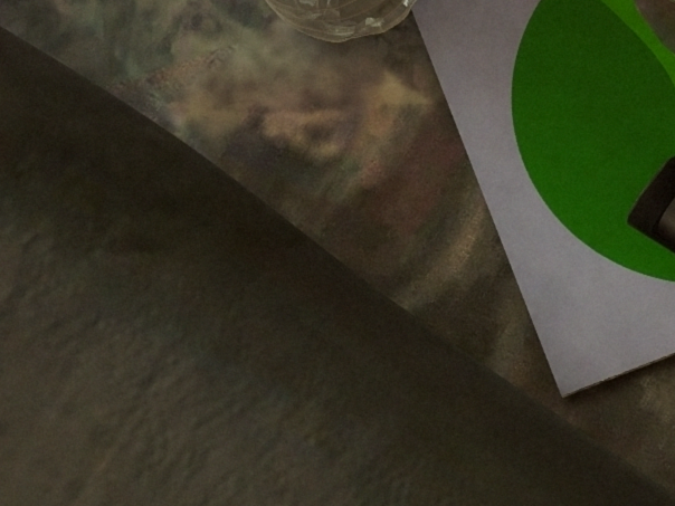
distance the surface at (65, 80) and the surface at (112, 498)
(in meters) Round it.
They're about 0.16 m apart.
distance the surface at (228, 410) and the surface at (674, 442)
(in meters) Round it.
They're about 0.18 m apart.
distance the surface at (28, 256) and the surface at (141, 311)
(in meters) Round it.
They're about 0.04 m apart.
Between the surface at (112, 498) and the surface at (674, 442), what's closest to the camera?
The surface at (112, 498) is nearer.
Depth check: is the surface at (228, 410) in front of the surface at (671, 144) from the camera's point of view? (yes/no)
Yes.
